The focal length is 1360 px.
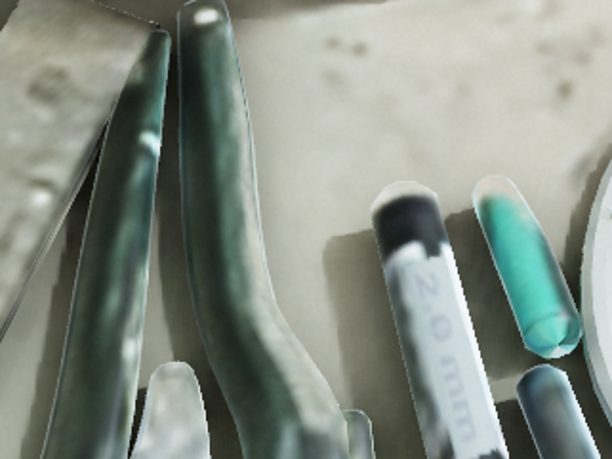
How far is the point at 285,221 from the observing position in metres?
0.345

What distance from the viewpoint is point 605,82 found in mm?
358

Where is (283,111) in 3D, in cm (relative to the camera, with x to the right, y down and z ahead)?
(-0.6, -3.1, 36.9)

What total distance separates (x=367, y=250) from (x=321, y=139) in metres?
0.040

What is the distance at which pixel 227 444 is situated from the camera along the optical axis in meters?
0.306

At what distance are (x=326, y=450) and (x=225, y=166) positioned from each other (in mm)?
89

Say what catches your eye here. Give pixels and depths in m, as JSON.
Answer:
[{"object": "pen", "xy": [532, 299], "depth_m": 0.301}]

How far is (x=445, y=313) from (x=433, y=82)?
90 mm

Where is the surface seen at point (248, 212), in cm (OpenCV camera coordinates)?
(-1.4, -0.4, 33.5)

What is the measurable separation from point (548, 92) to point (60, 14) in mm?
140

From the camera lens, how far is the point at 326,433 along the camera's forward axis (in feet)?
0.945

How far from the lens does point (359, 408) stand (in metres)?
0.306

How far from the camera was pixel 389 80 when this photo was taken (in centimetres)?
37.0

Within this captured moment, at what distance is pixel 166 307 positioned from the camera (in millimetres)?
333

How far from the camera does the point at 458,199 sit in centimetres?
34.1
